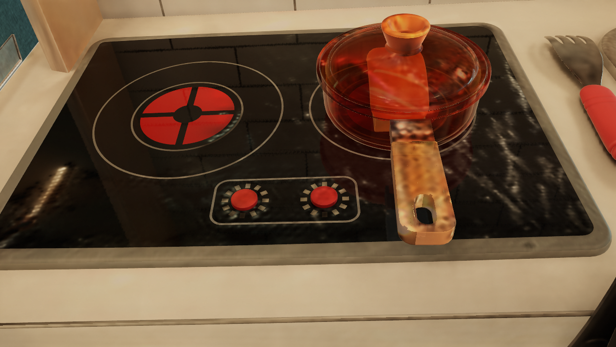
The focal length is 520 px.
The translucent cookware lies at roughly 243 mm from the camera.
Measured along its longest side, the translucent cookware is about 83 mm.
